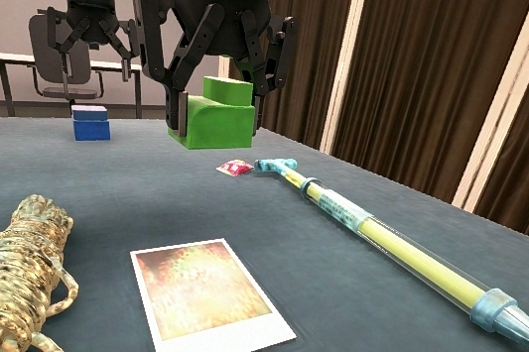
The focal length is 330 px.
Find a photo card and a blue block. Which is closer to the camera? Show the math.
Photo card: at (200, 324), depth ≈ 22.3 cm
Blue block: at (92, 119), depth ≈ 62.7 cm
Comparison: 22.3 < 62.7
Answer: photo card
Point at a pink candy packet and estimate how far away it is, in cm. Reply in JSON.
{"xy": [229, 170], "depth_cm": 53.8}
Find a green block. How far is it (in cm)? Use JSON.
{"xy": [219, 109], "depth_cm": 27.9}
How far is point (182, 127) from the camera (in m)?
0.276
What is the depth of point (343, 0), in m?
1.046
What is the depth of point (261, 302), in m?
0.249
